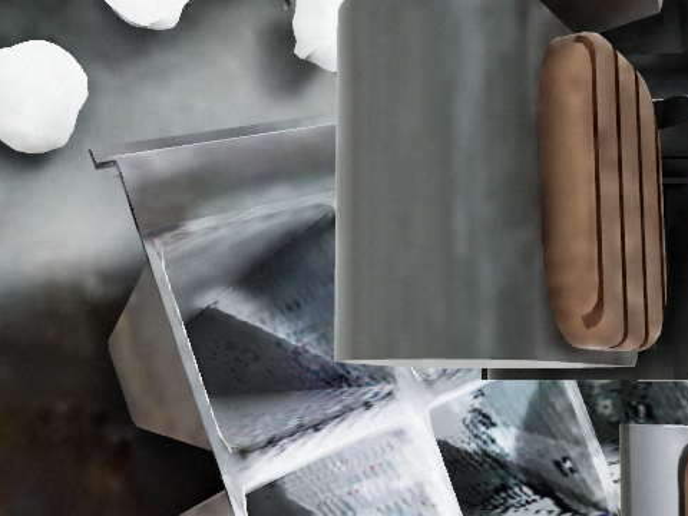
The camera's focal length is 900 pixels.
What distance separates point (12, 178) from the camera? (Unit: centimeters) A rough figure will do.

13 cm

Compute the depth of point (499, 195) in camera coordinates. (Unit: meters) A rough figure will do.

0.04 m

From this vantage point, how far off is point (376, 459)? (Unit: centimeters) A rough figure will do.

11 cm

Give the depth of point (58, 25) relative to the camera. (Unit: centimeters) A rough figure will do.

14 cm

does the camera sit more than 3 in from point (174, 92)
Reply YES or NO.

YES

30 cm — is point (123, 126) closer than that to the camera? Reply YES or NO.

YES

